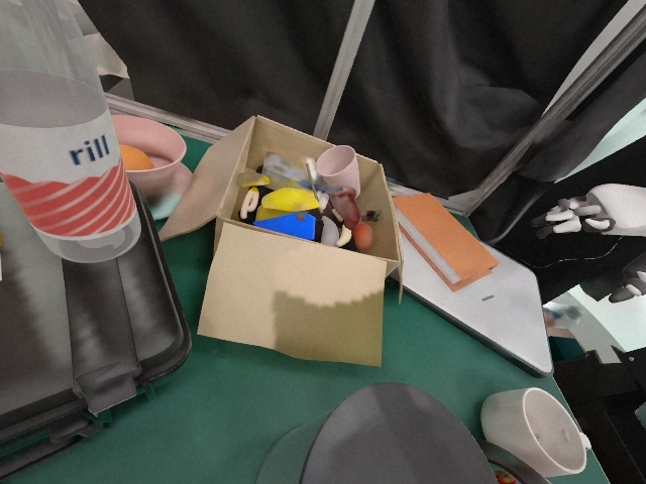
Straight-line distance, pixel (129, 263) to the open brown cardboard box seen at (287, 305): 15.4 cm.
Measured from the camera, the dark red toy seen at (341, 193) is 45.6 cm away.
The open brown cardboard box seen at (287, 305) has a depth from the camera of 30.3 cm.
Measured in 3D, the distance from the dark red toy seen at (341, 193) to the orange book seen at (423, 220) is 23.3 cm.
